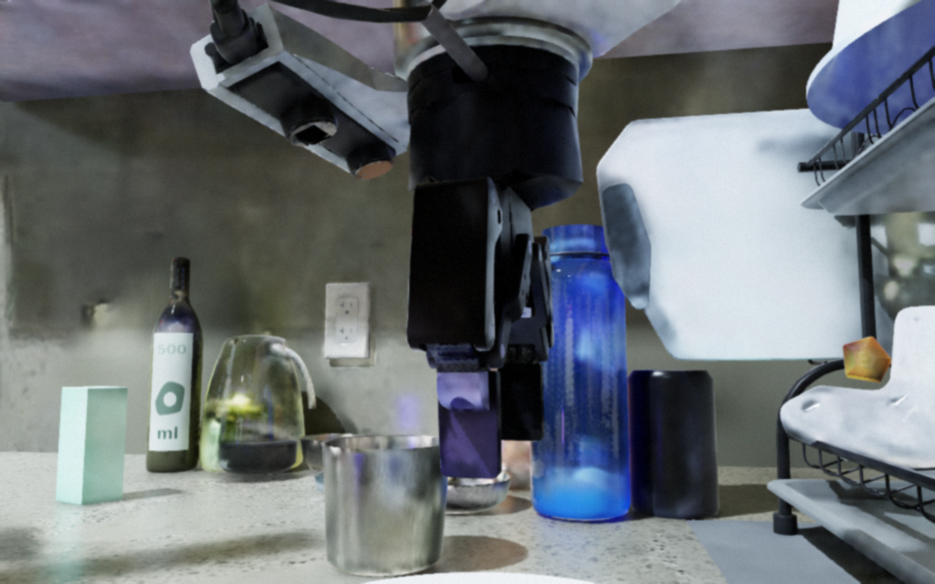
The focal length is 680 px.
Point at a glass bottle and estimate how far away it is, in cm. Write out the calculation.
Position in the image: (179, 380)
Opposite edges: (171, 472), (180, 256)
Size in the image = sqrt((180 - 171)^2 + (472 - 256)^2) = 216 px
Physical size ≈ 28.4 cm
Depth = focal length * physical size / size in the image = 680 * 28.4 / 216 = 89.4 cm
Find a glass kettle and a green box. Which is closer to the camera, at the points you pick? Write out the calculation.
Glass kettle: pixel (252, 398), depth ≈ 88.3 cm
Green box: pixel (91, 445), depth ≈ 68.2 cm
Depths: 68.2 < 88.3
Closer to the camera: green box
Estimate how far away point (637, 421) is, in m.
0.635
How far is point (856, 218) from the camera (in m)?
0.567
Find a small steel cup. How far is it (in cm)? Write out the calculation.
Position in the image: (379, 528)
Opposite edges: (325, 508), (446, 502)
Size in the image = sqrt((446 - 325)^2 + (508 - 502)^2) = 121 px
Physical size ≈ 8.3 cm
Depth = focal length * physical size / size in the image = 680 * 8.3 / 121 = 46.6 cm
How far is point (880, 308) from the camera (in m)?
0.577
